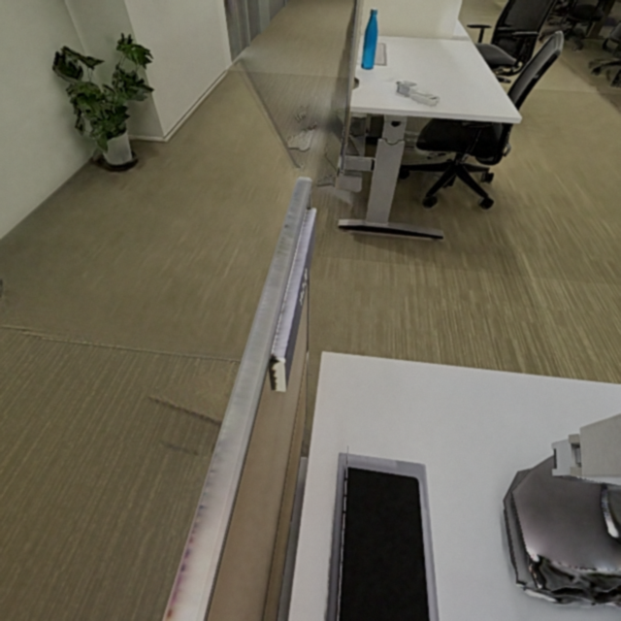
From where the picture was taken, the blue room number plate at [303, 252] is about 0.37m away.
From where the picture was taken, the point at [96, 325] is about 1.71m away.
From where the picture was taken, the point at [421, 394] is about 0.65m away.
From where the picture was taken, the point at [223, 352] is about 1.62m away.
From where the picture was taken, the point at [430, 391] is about 0.65m away.
